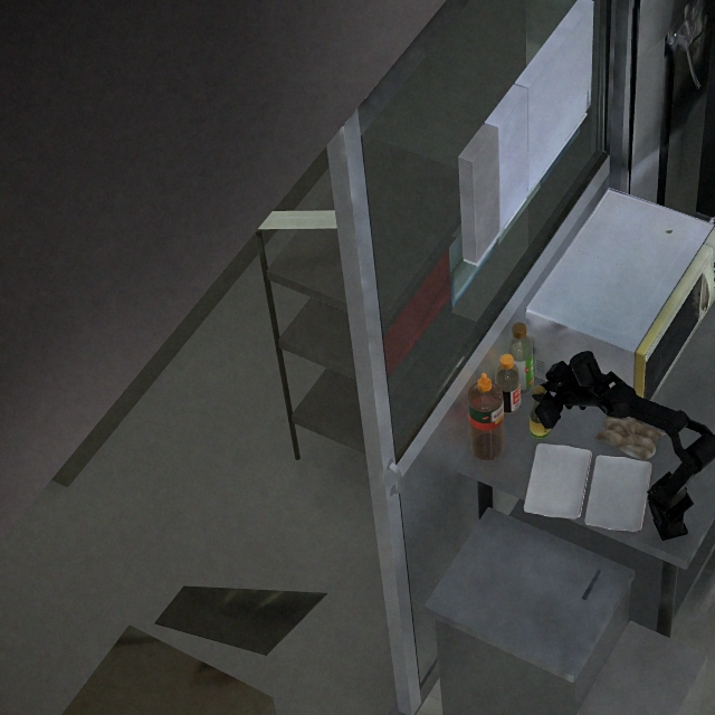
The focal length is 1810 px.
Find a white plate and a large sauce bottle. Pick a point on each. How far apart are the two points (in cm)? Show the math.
White plate: at (617, 503), depth ~ 428.5 cm
Large sauce bottle: at (487, 431), depth ~ 430.1 cm
Offset in the image plane ~ 34.8 cm
Depth offset = 430.1 - 428.5 = 1.6 cm
Straight-line distance = sqrt(offset in the image plane**2 + depth offset**2) = sqrt(34.8**2 + 1.6**2) = 34.8 cm
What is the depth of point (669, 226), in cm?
447.5
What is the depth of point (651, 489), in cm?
412.5
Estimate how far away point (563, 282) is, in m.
4.393
